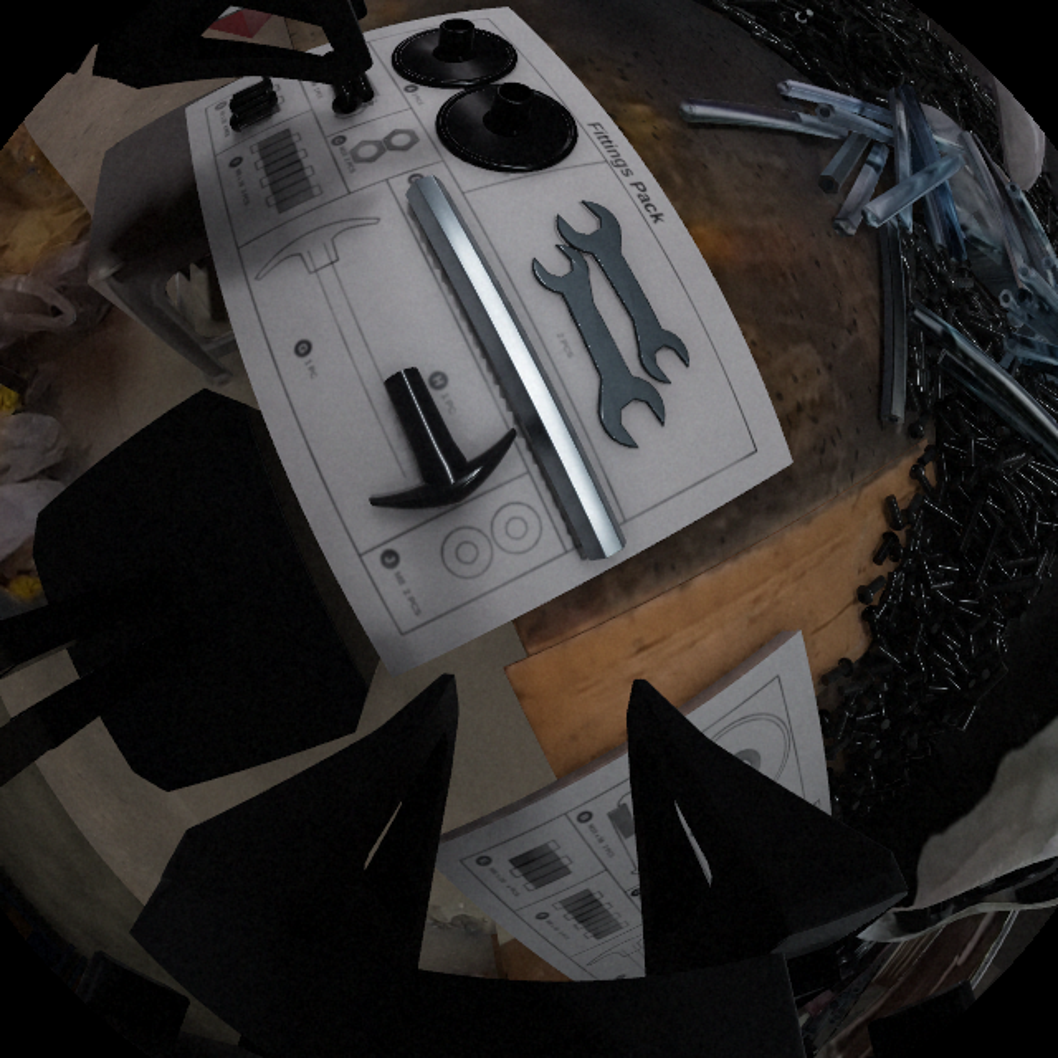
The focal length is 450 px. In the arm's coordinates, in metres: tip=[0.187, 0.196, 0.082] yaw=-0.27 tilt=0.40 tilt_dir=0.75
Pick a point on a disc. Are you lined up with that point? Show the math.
Disc: pixel (435, 52)
Going straight down, the gripper lands at: (502, 612)
Offset right in the picture ≈ -0.053 m
Offset up in the picture ≈ 0.315 m
Picture right, in the arm's axes = (cos(yaw), sin(yaw)) = (cos(-0.27), sin(-0.27)) = (0.964, -0.267)
Picture up, in the arm's axes = (-sin(yaw), cos(yaw)) = (0.267, 0.964)
Move = offset right × picture right + offset up × picture up = -0.053 × (0.964, -0.267) + 0.315 × (0.267, 0.964) = (0.033, 0.318) m
Goal = tip + move = (0.187, 0.196) + (0.033, 0.318) = (0.220, 0.514) m
Length of the move = √(0.033² + 0.318²) = 0.320 m
Lined up (within 0.02 m)? 0.320 ≥ 0.02, so no
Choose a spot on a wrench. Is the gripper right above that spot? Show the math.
Wrench: pixel (615, 397)
Going straight down, the gripper lands at: (502, 612)
Offset right in the picture ≈ 0.048 m
Offset up in the picture ≈ 0.094 m
Picture right, in the arm's axes = (cos(yaw), sin(yaw)) = (cos(-0.27), sin(-0.27)) = (0.964, -0.267)
Picture up, in the arm's axes = (-sin(yaw), cos(yaw)) = (0.267, 0.964)
Move = offset right × picture right + offset up × picture up = 0.048 × (0.964, -0.267) + 0.094 × (0.267, 0.964) = (0.071, 0.078) m
Goal = tip + move = (0.187, 0.196) + (0.071, 0.078) = (0.258, 0.274) m
Length of the move = √(0.071² + 0.078²) = 0.105 m
Lined up (within 0.02 m)? 0.105 ≥ 0.02, so no
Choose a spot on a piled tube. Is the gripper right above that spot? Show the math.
Piled tube: pixel (901, 197)
Going straight down, the gripper lands at: (502, 612)
Offset right in the picture ≈ 0.272 m
Offset up in the picture ≈ 0.283 m
Picture right, in the arm's axes = (cos(yaw), sin(yaw)) = (cos(-0.27), sin(-0.27)) = (0.964, -0.267)
Picture up, in the arm's axes = (-sin(yaw), cos(yaw)) = (0.267, 0.964)
Move = offset right × picture right + offset up × picture up = 0.272 × (0.964, -0.267) + 0.283 × (0.267, 0.964) = (0.338, 0.200) m
Goal = tip + move = (0.187, 0.196) + (0.338, 0.200) = (0.525, 0.396) m
Length of the move = √(0.338² + 0.200²) = 0.393 m
Lined up (within 0.02 m)? 0.393 ≥ 0.02, so no
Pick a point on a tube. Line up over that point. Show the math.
Tube: pixel (438, 228)
Going straight down, the gripper lands at: (502, 612)
Offset right in the picture ≈ -0.033 m
Offset up in the picture ≈ 0.162 m
Picture right, in the arm's axes = (cos(yaw), sin(yaw)) = (cos(-0.27), sin(-0.27)) = (0.964, -0.267)
Picture up, in the arm's axes = (-sin(yaw), cos(yaw)) = (0.267, 0.964)
Move = offset right × picture right + offset up × picture up = -0.033 × (0.964, -0.267) + 0.162 × (0.267, 0.964) = (0.011, 0.165) m
Goal = tip + move = (0.187, 0.196) + (0.011, 0.165) = (0.198, 0.361) m
Length of the move = √(0.011² + 0.165²) = 0.165 m
Already lined up (within 0.02 m)? 0.165 ≥ 0.02, so no
